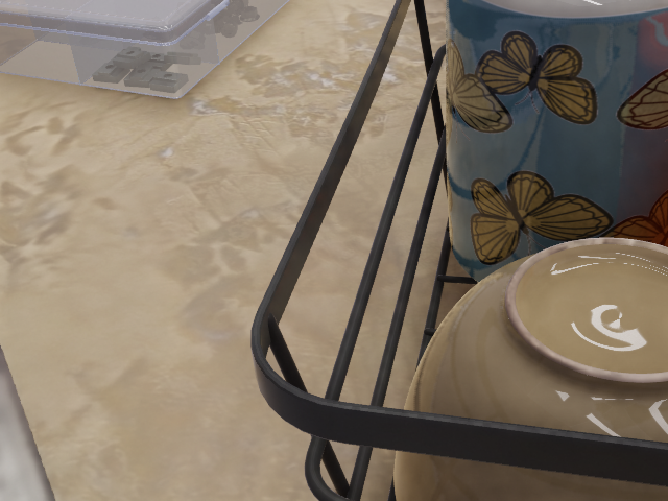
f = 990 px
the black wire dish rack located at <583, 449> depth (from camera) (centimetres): 17
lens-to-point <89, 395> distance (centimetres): 36
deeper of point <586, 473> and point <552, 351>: point <552, 351>
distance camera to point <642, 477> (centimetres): 17
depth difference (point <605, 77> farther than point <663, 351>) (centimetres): 5
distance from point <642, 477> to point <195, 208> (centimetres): 31
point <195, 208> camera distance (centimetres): 45
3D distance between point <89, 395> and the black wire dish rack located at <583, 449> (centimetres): 23
